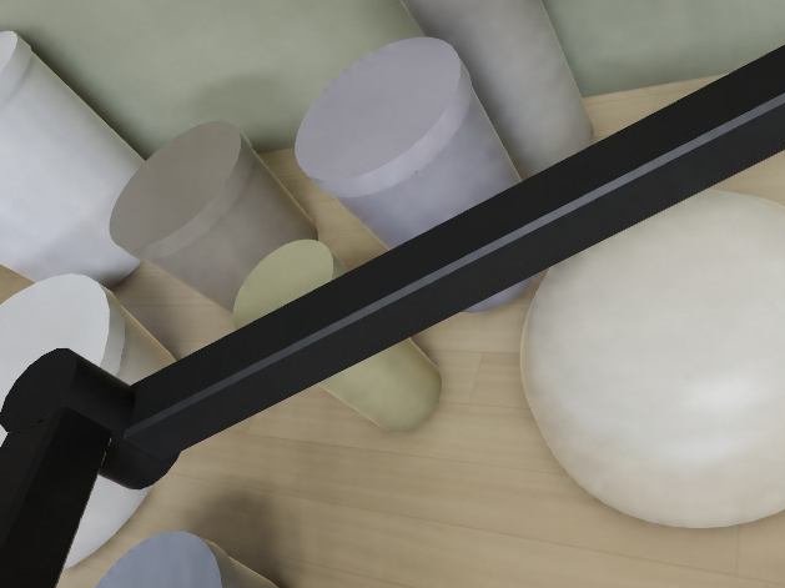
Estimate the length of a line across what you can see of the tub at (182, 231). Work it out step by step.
True size ≈ 11.0 cm
Edges: (154, 266), (268, 168)
Size in pixels = √((268 − 154)² + (266 − 168)²) = 150 px
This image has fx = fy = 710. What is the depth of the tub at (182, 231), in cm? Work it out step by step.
Depth = focal length × true size ÷ size in pixels = 710 × 11.0 ÷ 150 = 52.1 cm
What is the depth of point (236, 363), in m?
0.233
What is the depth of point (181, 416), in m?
0.236
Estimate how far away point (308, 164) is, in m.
0.396
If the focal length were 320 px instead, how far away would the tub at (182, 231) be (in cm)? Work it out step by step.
Depth = focal length × true size ÷ size in pixels = 320 × 11.0 ÷ 150 = 23.5 cm
